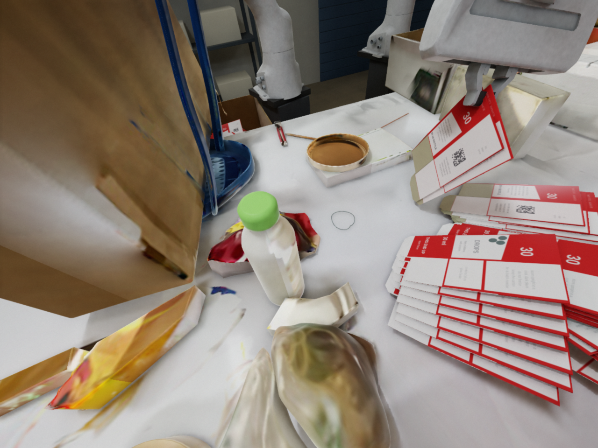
> Note to self: check how much farther the blue plastic basket at column 229, row 175 is from the camera than the flat box at column 482, row 197. (Unit: m) Leave out the unit.
0.143
> Distance, the spot at column 156, row 374 to the flat box at column 482, row 197? (Unit: m) Leave out the unit.
0.602
> Can you tell if the orange yellow box at column 105, row 368 is more than 0.12m away from the camera?
yes
> farther from camera: the spot at column 461, row 269 or the spot at column 34, row 131?
spot at column 461, row 269
> What is the depth value of the spot at column 84, row 10? (Unit: m) Leave out the unit.
0.274
> Say whether the spot at column 367, row 195 is located less than 0.2m from the camera that shot this.
no
